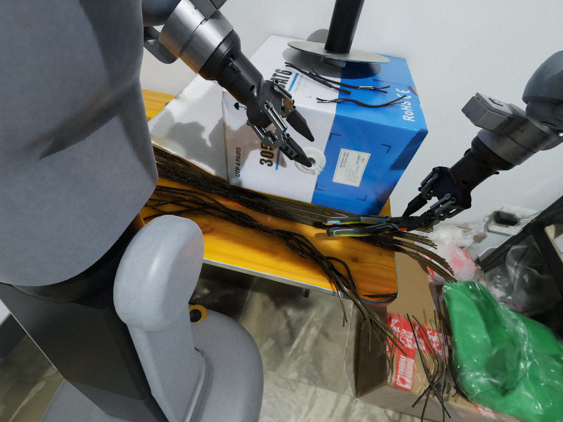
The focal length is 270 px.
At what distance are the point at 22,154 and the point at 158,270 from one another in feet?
0.540

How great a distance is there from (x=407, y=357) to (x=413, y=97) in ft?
2.393

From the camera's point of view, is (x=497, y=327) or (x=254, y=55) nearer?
(x=254, y=55)

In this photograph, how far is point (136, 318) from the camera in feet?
0.948

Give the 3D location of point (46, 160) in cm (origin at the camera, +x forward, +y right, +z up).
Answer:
(16.8, -14.7, 3.1)

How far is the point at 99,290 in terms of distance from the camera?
12.13 inches

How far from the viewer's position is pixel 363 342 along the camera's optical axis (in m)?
1.064

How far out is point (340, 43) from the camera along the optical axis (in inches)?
22.84

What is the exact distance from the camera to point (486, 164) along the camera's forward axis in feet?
1.323

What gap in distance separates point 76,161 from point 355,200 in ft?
1.761

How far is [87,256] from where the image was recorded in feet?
0.776

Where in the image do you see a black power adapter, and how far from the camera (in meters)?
[503,218], 0.983 meters

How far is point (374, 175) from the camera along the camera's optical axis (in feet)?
1.852

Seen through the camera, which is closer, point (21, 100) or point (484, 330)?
point (21, 100)

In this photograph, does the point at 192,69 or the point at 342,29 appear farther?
the point at 342,29

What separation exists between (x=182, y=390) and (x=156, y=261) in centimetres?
44.7

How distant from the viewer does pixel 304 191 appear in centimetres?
63.7

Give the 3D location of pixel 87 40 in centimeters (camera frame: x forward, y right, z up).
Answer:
(14.7, -10.6, 9.3)
